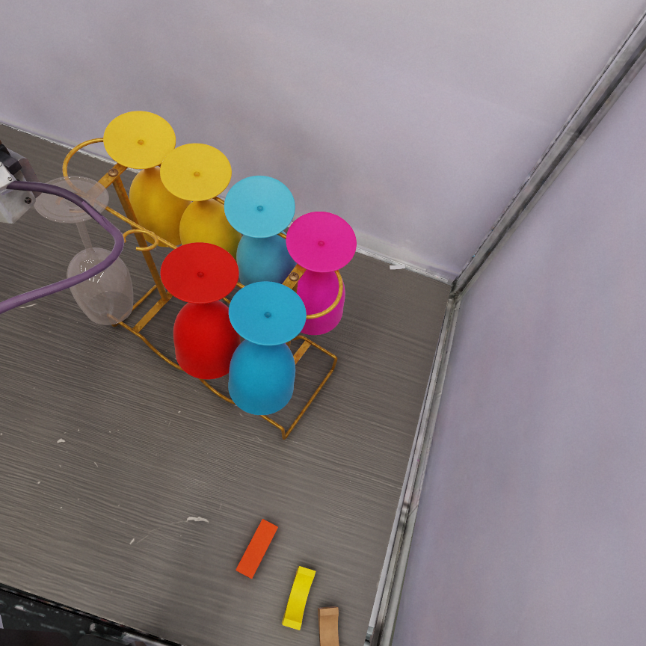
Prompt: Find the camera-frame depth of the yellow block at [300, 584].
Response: It's 0.657 m away.

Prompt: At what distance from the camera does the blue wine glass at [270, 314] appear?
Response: Depth: 0.487 m.

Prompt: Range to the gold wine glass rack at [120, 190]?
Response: Around 0.561 m.

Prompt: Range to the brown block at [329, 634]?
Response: The depth is 0.635 m.

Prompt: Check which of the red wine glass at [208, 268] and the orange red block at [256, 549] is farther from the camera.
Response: I'd go with the orange red block.

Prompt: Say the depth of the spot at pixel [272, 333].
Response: It's about 0.469 m away.

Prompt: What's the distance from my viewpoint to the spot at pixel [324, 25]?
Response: 0.653 m.

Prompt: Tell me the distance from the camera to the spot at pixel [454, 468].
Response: The depth is 0.700 m.

